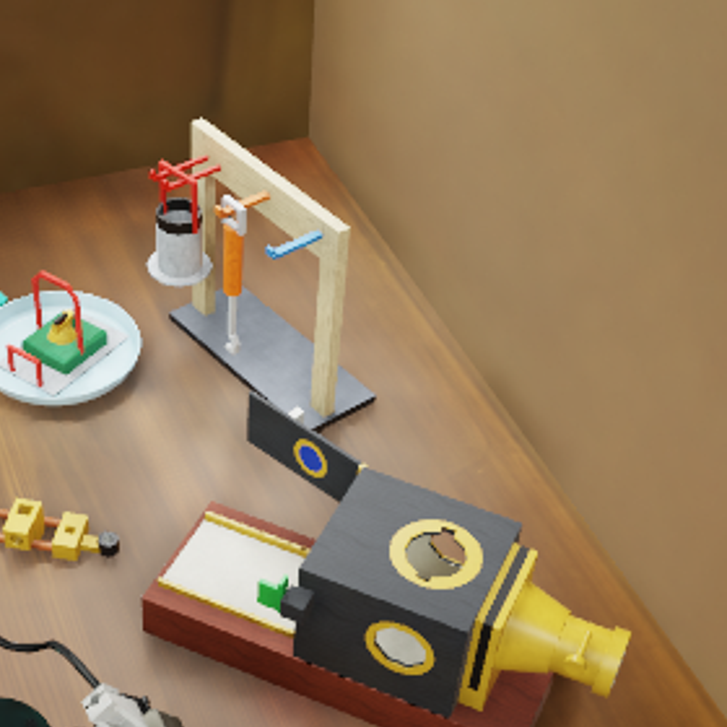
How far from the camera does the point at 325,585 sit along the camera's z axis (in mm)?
1165

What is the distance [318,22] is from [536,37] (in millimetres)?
550

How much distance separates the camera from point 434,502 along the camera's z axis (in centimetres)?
123.7

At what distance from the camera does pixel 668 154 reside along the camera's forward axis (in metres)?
1.222

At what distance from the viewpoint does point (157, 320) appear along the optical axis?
166.4cm

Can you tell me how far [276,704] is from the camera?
4.136ft

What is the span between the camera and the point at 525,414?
1550 mm

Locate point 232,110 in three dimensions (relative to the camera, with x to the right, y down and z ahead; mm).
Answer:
(-173, -326, 1910)

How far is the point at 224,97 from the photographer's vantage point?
6.210ft

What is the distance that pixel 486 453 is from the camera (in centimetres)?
153.7

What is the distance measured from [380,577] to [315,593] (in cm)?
5.7

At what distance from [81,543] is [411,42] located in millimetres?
670

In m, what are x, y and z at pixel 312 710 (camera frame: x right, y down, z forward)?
(-0.046, 0.312, 1.260)

